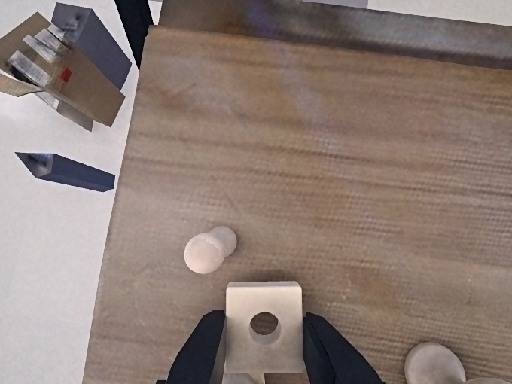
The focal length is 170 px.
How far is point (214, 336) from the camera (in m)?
0.078
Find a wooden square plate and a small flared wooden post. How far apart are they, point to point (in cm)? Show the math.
Wooden square plate: at (255, 356), depth ≈ 9.2 cm
Small flared wooden post: at (213, 248), depth ≈ 7.9 cm
Offset across the image ≈ 6.5 cm
Depth offset = 9.2 - 7.9 = 1.3 cm
Straight-line distance = sqrt(offset across the image^2 + depth offset^2) = sqrt(6.5^2 + 1.3^2) = 6.6 cm
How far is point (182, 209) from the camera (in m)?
0.140
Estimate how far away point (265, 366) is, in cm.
9.1
